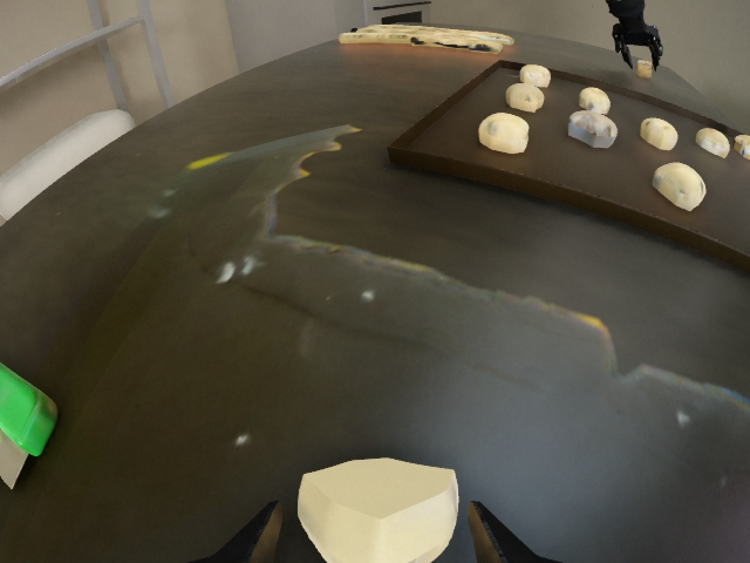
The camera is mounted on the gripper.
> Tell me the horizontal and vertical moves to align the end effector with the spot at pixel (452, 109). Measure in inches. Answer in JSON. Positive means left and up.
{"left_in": -3.1, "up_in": 7.8}
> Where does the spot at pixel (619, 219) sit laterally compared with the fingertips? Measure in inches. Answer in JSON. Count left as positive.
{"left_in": -6.1}
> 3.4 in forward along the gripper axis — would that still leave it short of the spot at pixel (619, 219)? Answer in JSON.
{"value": true}
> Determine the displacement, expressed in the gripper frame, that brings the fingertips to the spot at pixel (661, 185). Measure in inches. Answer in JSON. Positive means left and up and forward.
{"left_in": -8.6, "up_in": 4.6, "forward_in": 5.7}
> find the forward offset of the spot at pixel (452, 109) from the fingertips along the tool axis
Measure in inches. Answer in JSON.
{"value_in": 10.9}
